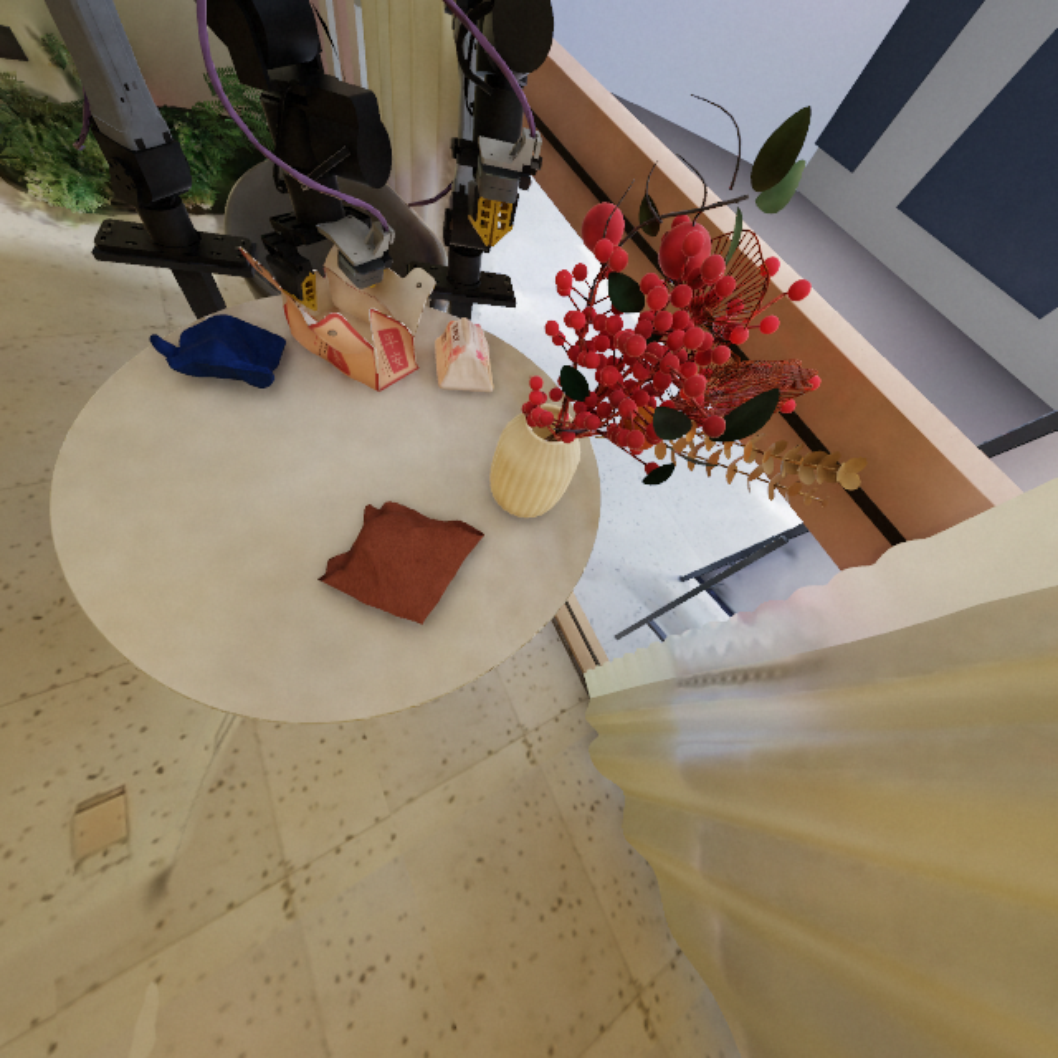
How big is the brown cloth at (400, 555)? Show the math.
True size ≈ 12.1 cm
Endpoints: (358, 534), (450, 581)
Size in pixels = √((450 - 358)² + (581 - 534)²) = 103 px
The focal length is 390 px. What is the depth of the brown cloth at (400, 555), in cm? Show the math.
Distance from the camera = focal length × true size / size in pixels = 390 × 12.1 / 103 = 45.8 cm
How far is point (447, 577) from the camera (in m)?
0.487
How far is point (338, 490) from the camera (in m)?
0.530
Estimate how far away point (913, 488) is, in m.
0.395
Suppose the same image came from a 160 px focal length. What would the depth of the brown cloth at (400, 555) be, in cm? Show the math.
Distance from the camera = focal length × true size / size in pixels = 160 × 12.1 / 103 = 18.8 cm
